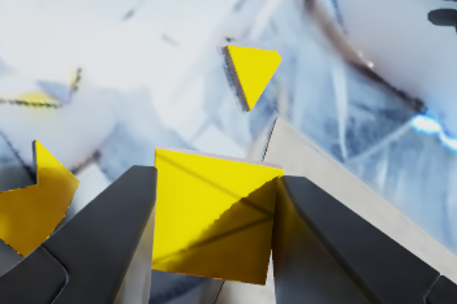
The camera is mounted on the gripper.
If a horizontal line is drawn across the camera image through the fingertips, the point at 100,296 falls below it.
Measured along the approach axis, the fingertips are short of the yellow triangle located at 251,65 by 0.115 meters.
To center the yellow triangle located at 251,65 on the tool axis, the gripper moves 0.020 meters right and 0.019 meters down.
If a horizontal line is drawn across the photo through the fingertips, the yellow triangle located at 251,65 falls above it.
